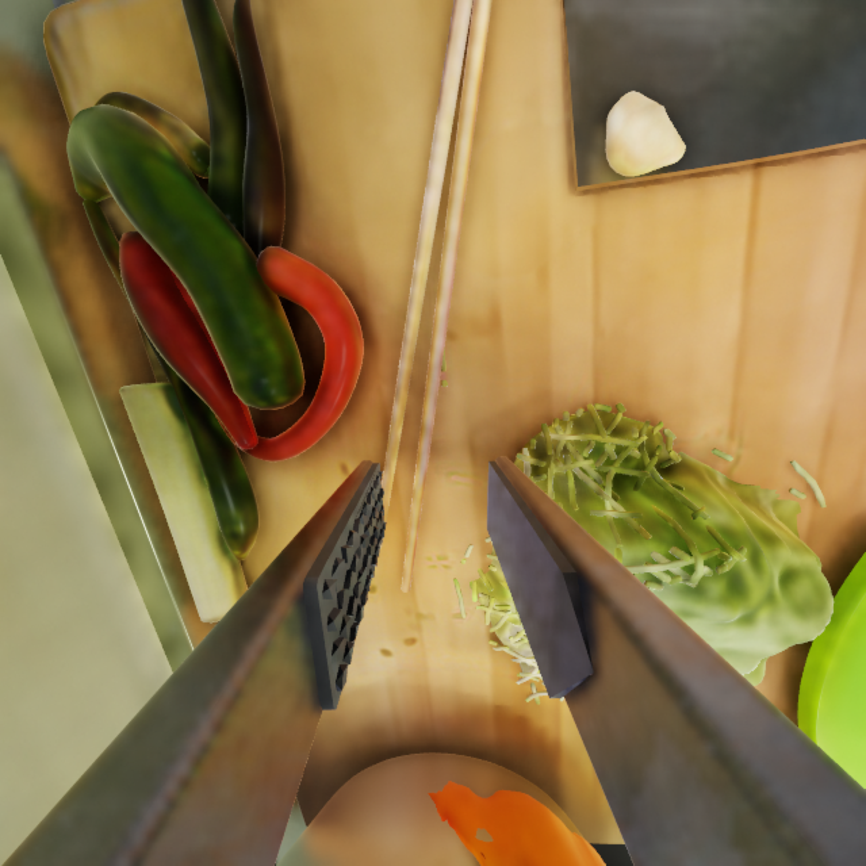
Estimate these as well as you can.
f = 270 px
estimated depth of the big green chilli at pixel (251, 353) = 0.10 meters
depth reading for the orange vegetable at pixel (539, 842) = 0.12 meters
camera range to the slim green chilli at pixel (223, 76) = 0.09 meters
